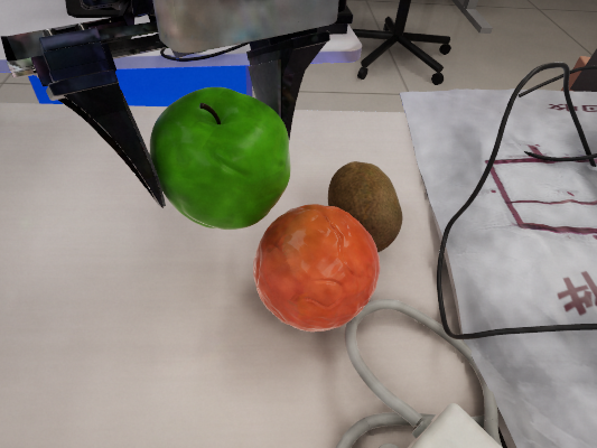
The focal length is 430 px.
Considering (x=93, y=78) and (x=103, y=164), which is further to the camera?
(x=103, y=164)

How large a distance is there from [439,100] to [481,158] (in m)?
0.135

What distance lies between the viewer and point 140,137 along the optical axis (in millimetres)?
216

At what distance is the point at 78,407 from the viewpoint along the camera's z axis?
0.234 metres

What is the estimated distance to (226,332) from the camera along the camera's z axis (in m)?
0.271

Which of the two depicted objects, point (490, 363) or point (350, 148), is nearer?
point (490, 363)

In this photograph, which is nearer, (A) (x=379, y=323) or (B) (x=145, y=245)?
(A) (x=379, y=323)

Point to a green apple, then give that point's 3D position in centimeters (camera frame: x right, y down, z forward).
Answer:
(207, 156), at (-4.6, -3.4, 21.4)

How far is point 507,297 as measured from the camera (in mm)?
279

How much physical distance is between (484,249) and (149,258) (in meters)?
0.240

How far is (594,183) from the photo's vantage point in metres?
0.346

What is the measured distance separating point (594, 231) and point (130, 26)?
324mm

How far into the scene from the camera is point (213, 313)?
28.0 cm

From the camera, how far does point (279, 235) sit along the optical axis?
0.237m

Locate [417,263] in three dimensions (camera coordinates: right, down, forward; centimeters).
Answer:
(8.9, 3.0, 32.0)

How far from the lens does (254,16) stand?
153 millimetres

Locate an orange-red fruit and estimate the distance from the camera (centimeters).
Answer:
(327, 257), 22.6 centimeters

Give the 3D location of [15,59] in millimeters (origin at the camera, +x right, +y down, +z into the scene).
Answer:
(-125, -72, 188)

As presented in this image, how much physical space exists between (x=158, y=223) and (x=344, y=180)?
0.484 feet
